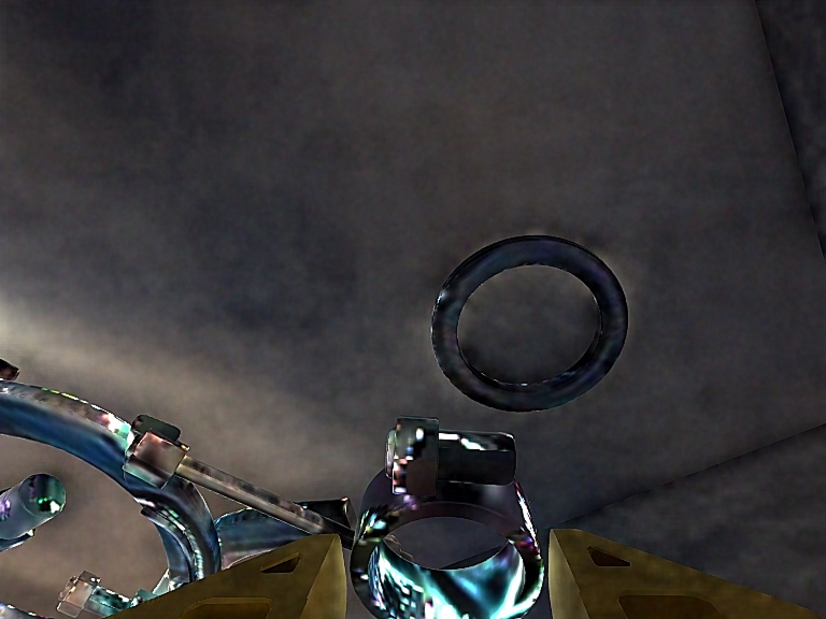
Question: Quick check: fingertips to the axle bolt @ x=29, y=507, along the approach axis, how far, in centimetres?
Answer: 4.0 cm

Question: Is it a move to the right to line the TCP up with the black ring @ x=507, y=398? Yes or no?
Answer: yes

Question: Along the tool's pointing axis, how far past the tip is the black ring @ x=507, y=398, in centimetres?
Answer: 5.1 cm

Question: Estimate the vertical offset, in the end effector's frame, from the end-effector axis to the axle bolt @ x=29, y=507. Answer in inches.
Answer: 1.2 in down

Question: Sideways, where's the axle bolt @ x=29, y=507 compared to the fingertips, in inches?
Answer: 4.3 in left

